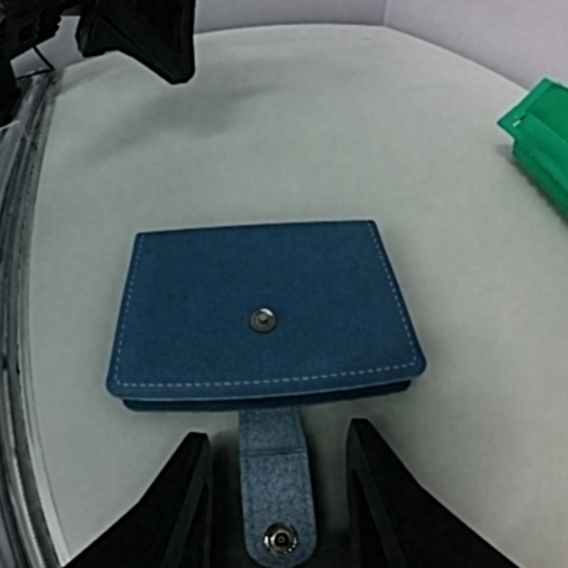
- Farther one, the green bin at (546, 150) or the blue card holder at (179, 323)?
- the green bin
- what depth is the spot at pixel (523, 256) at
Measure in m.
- 0.161 metres
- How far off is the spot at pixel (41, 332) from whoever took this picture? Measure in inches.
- 4.8 inches
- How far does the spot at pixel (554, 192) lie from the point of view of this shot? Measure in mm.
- 192 millimetres
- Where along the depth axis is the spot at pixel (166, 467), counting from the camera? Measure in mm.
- 71 millimetres
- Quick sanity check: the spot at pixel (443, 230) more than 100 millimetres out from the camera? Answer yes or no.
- yes
